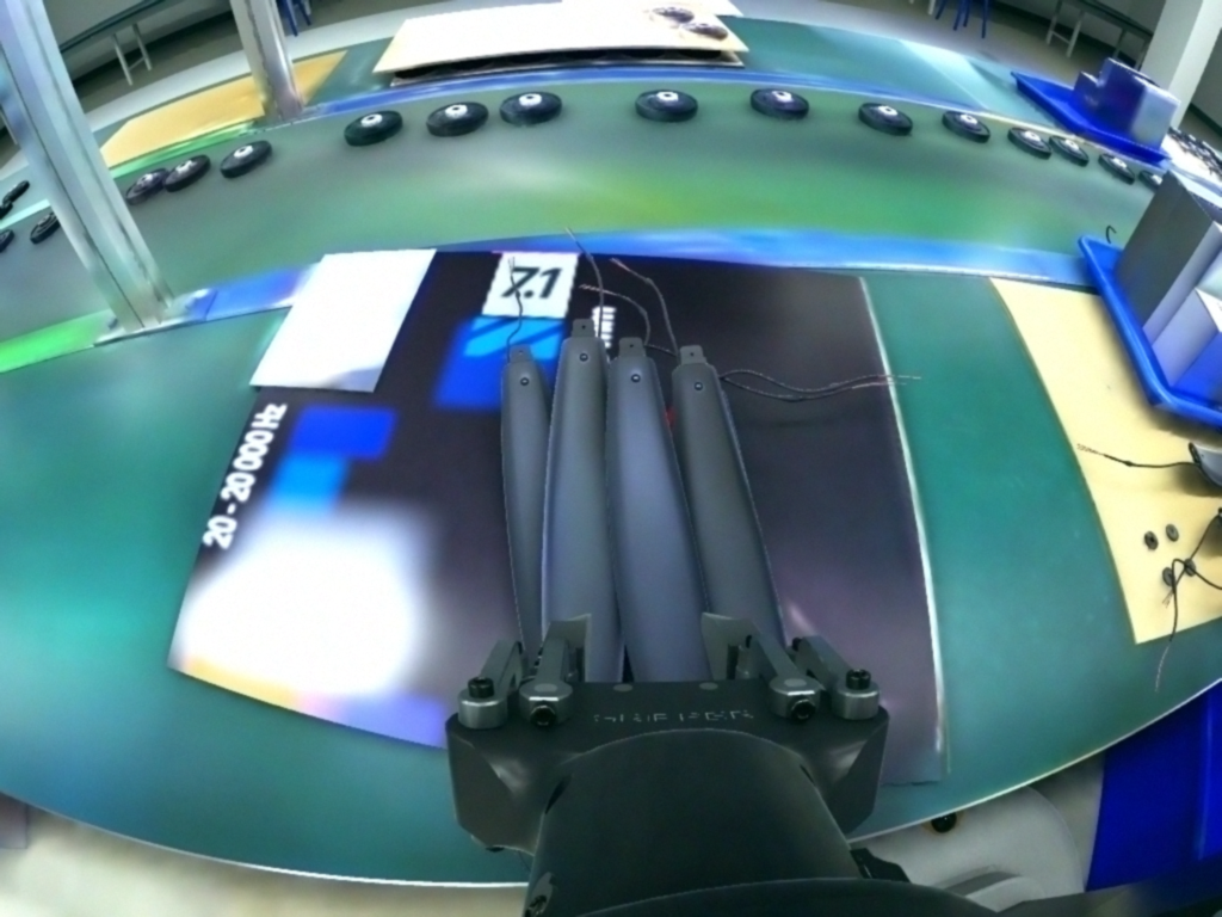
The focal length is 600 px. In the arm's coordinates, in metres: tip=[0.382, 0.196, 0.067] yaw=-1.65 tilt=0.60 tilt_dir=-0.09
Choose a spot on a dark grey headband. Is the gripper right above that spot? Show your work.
Dark grey headband: pixel (655, 653)
Spot straight below the gripper: (642, 644)
Gap right in the image ~ 0.005 m
Gap up in the image ~ -0.005 m
Image right, in the arm's axes = (cos(yaw), sin(yaw)) = (cos(-1.65), sin(-1.65)) = (-0.079, -0.997)
Image up, in the arm's axes = (-sin(yaw), cos(yaw)) = (0.997, -0.079)
Move = gap right * image right + gap up * image up = 0.005 * (-0.079, -0.997) + (-0.005) * (0.997, -0.079) = (-0.005, -0.005) m
Target = tip + move = (0.382, 0.196) + (-0.005, -0.005) = (0.377, 0.191) m
Length of the move = sqrt((-0.005)**2 + (-0.005)**2) = 0.007 m
Lined up (within 0.02 m)? 0.007 < 0.02, so yes
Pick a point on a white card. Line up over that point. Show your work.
White card: pixel (326, 314)
Spot straight below the gripper: (642, 644)
Gap right in the image ~ -0.241 m
Gap up in the image ~ 0.260 m
Image right, in the arm's axes = (cos(yaw), sin(yaw)) = (cos(-1.65), sin(-1.65)) = (-0.079, -0.997)
Image up, in the arm's axes = (-sin(yaw), cos(yaw)) = (0.997, -0.079)
Move = gap right * image right + gap up * image up = -0.241 * (-0.079, -0.997) + 0.260 * (0.997, -0.079) = (0.278, 0.220) m
Target = tip + move = (0.382, 0.196) + (0.278, 0.220) = (0.660, 0.416) m
Length of the move = sqrt(0.278**2 + 0.220**2) = 0.355 m
Already lined up (within 0.02 m)? 0.355 >= 0.02, so no
